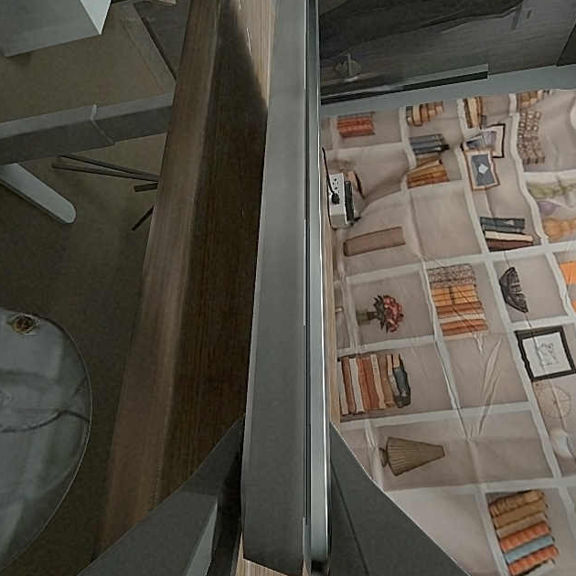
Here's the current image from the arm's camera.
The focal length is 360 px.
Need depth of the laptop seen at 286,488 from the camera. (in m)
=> Roughly 0.063m from the viewpoint.
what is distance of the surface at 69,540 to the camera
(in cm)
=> It's roughly 110.1cm from the lens.
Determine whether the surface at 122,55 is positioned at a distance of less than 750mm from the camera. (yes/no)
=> No.
